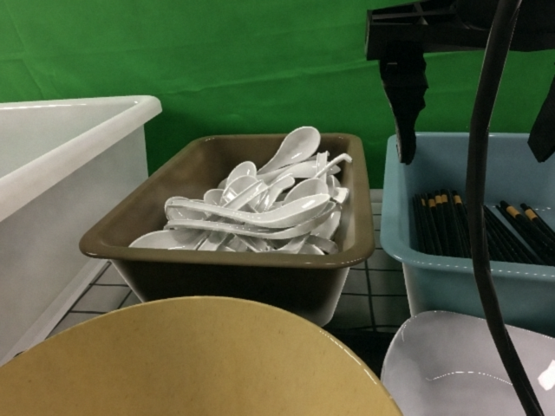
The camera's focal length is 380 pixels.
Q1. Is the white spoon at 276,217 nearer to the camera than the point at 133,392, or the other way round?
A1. The point at 133,392

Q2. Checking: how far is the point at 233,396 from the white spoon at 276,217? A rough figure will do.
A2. 0.17 m

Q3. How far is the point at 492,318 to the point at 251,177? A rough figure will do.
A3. 0.33 m

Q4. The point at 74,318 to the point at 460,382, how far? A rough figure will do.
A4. 0.32 m

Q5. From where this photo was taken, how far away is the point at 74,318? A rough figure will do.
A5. 0.35 m

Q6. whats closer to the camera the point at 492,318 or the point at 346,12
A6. The point at 492,318

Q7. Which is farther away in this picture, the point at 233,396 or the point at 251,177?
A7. The point at 251,177

